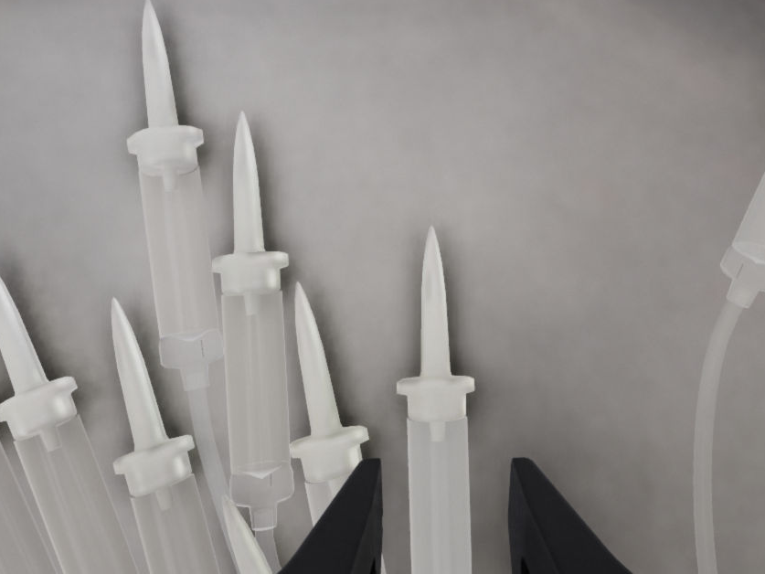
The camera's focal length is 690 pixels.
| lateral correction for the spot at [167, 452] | Left |
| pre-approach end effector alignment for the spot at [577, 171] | Right: 1.2 in, up: 1.5 in |
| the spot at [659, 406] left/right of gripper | Right |
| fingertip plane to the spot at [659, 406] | 1.1 in |
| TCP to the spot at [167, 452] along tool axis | 0.6 in |
